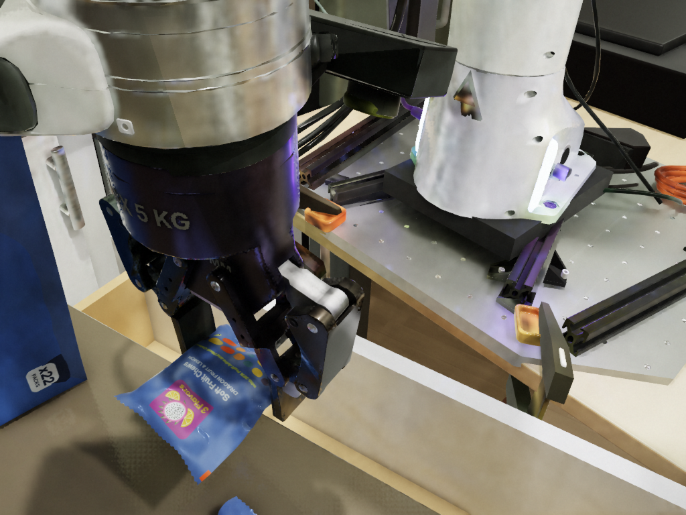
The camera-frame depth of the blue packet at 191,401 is 30.9 cm.
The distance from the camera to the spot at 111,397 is 39.9 cm.
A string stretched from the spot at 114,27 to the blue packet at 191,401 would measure 20.5 cm.
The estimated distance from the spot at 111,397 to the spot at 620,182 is 64.7 cm.
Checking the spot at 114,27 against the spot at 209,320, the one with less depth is the spot at 114,27.
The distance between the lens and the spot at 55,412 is 38.7 cm.
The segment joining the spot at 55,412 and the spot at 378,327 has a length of 141.3 cm.
